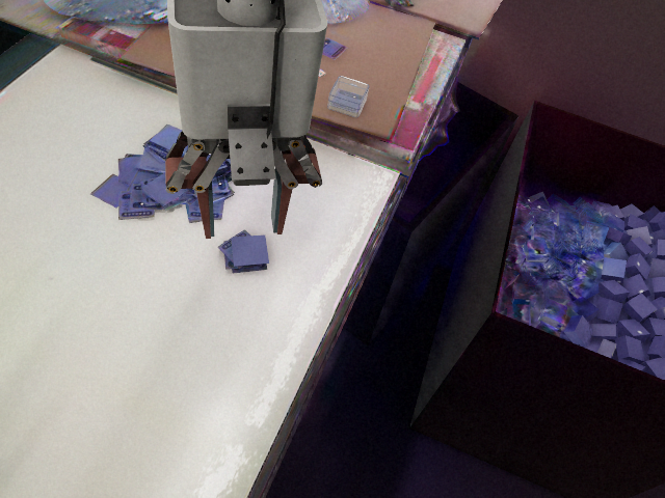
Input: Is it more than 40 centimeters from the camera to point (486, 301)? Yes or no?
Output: Yes
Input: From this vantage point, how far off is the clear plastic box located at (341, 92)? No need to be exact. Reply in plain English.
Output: The clear plastic box located at (341, 92) has a depth from the camera of 62 centimeters.
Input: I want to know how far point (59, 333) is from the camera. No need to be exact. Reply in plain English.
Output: The distance from the camera to point (59, 333) is 46 centimeters.
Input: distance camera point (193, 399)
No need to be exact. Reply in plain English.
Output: The depth of point (193, 399) is 44 centimeters.
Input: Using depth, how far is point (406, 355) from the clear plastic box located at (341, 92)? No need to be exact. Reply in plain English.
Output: In the real scene, point (406, 355) and the clear plastic box located at (341, 92) are separated by 85 centimeters, point to point.
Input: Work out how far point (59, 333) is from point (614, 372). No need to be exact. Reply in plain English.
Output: The distance separating point (59, 333) and point (614, 372) is roughly 72 centimeters.
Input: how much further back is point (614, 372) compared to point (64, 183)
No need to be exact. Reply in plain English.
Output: Seen from the camera, point (614, 372) lies further off than point (64, 183) by about 26 centimeters.
